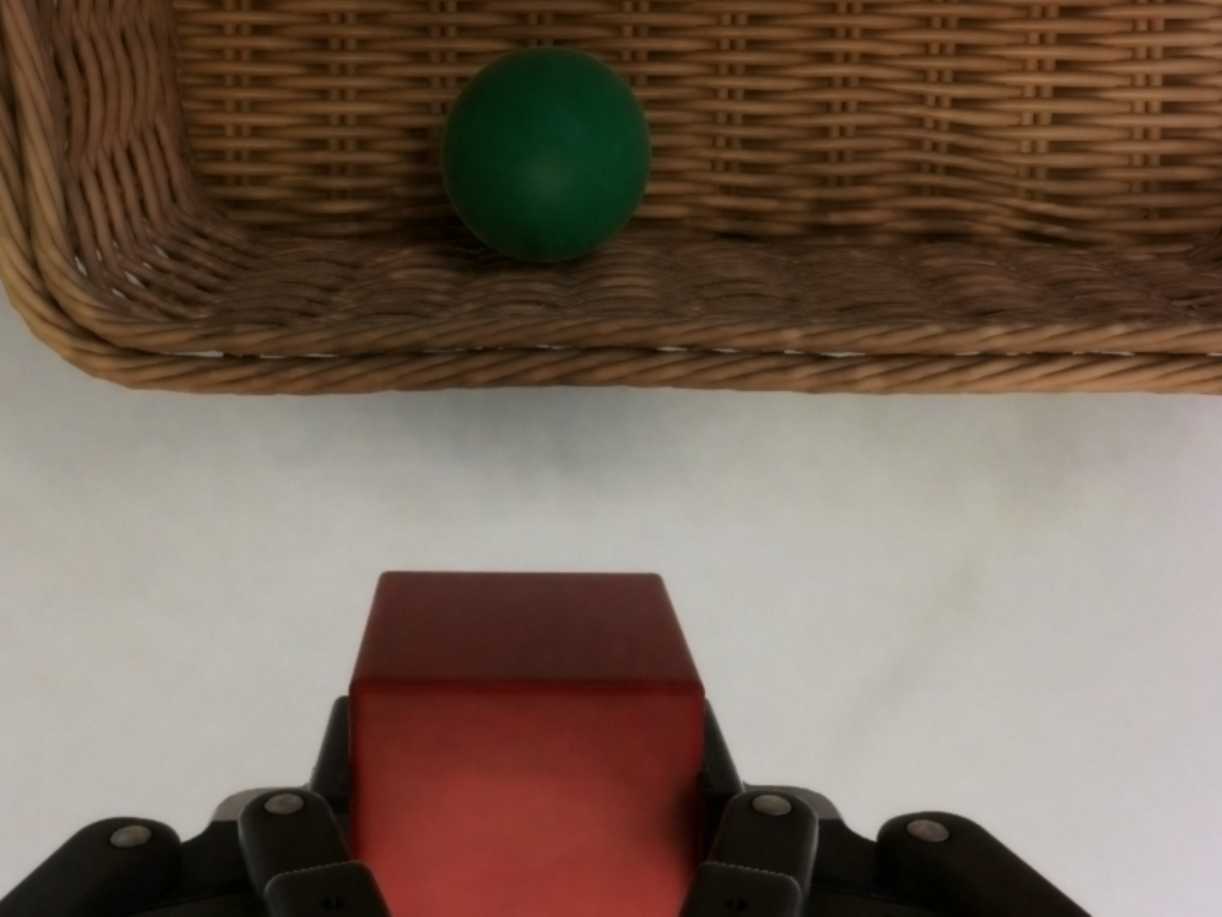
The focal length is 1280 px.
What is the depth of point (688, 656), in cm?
18.6
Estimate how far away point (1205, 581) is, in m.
0.32
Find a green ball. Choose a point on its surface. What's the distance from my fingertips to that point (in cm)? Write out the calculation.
Where the fingertips would meet: pixel (520, 740), depth ≈ 21.3 cm
Green ball: pixel (569, 120), depth ≈ 24.7 cm
Ahead = object depth − fingertip depth = 24.7 − 21.3 = 3.4 cm
Right of the fingertips ≈ 1.0 cm
Down from the fingertips ≈ -11.2 cm
Straight-line distance = √(ahead² + right² + down²) = √(3.4² + 1.0² + (-11.2)²) = 11.7 cm
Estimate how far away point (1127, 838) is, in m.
0.34
